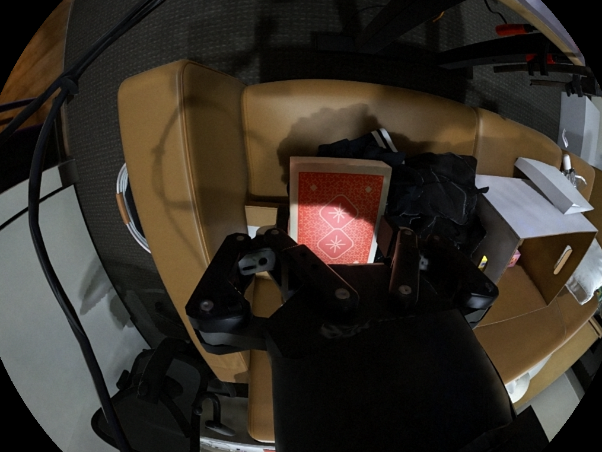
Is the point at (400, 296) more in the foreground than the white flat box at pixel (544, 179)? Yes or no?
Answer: yes
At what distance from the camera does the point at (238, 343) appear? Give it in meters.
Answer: 0.076 meters
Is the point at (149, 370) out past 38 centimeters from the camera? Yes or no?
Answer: yes
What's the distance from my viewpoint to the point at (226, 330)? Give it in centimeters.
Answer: 7.4 centimeters
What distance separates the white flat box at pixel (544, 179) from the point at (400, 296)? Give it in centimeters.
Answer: 67.8 centimeters
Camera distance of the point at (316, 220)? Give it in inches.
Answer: 6.0 inches
